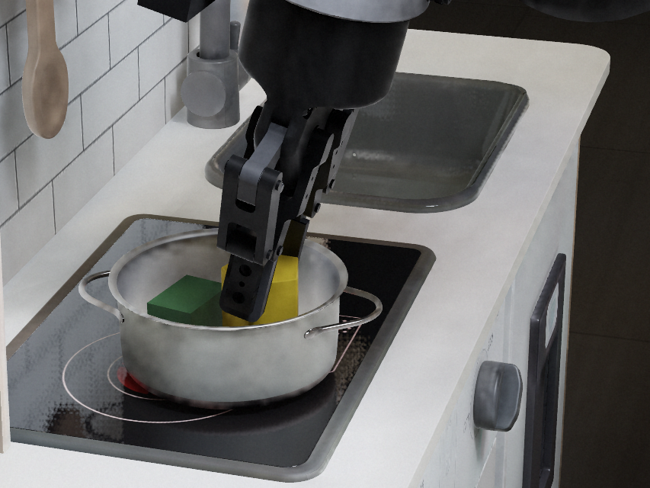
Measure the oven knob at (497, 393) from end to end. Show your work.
True span ≈ 3.9 cm
Endpoints: (492, 430), (502, 362)
Span in the image = √((502 - 492)² + (430 - 362)²) = 69 px
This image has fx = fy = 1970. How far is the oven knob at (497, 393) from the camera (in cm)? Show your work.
Depth = focal length × true span / span in the image = 1970 × 3.9 / 69 = 111.3 cm
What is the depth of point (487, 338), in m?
1.147
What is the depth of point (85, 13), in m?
1.203
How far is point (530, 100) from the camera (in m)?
1.404
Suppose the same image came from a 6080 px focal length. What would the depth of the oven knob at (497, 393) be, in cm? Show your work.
Depth = focal length × true span / span in the image = 6080 × 3.9 / 69 = 343.7 cm
